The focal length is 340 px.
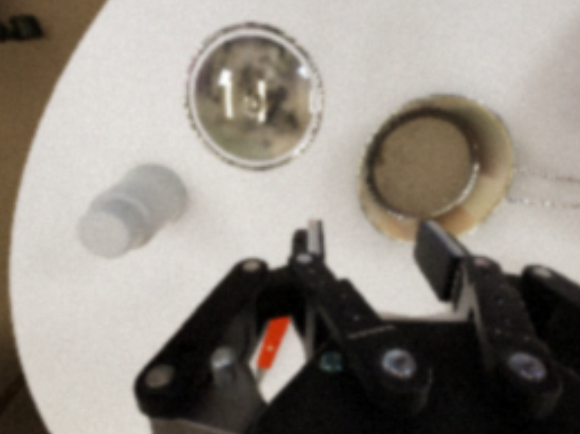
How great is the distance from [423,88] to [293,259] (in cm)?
16.3

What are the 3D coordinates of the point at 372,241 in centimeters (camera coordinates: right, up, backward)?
(6.7, -1.9, -26.0)

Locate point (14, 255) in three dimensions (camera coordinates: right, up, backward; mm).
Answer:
(-211, -30, -279)

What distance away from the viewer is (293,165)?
0.790 feet

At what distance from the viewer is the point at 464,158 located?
23.1 centimetres

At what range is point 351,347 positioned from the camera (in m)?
0.075

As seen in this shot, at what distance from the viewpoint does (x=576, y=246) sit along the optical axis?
253mm

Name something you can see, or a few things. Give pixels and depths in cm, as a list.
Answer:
- silver lid (237, 111): 22.1 cm
- small silver pan (432, 174): 23.6 cm
- grey stepped cylinder (131, 223): 19.1 cm

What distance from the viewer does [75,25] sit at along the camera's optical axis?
871mm

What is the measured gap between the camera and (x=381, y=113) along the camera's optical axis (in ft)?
0.736

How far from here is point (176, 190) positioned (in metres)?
0.239

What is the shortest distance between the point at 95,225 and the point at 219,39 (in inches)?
5.16

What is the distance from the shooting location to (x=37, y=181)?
0.836 ft
